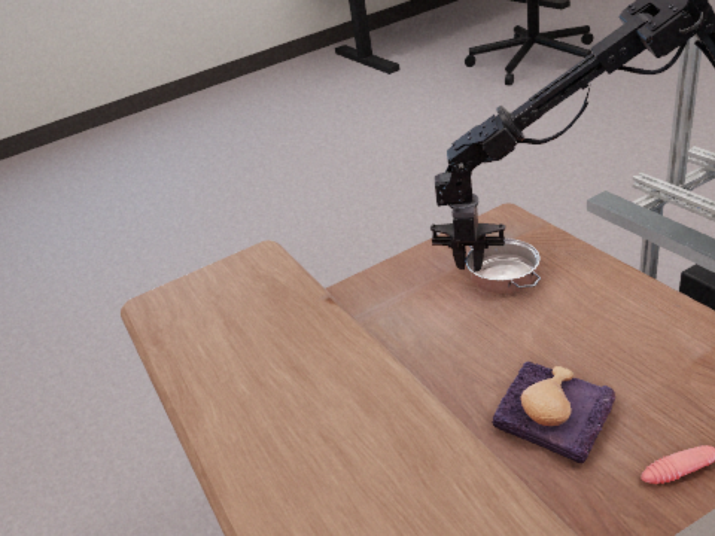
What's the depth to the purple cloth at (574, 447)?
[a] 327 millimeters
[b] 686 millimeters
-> [b]
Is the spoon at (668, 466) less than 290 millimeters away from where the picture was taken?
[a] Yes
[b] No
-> [b]
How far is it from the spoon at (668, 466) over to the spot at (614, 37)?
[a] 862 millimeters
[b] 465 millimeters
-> [b]
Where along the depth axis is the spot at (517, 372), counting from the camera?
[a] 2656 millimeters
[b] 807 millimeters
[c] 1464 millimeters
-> [b]
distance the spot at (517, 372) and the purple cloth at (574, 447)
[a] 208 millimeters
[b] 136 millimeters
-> [b]
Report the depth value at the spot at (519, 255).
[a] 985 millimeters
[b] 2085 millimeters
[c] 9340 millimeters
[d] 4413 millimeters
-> [a]
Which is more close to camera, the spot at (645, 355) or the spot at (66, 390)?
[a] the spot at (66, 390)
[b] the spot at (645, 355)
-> [b]
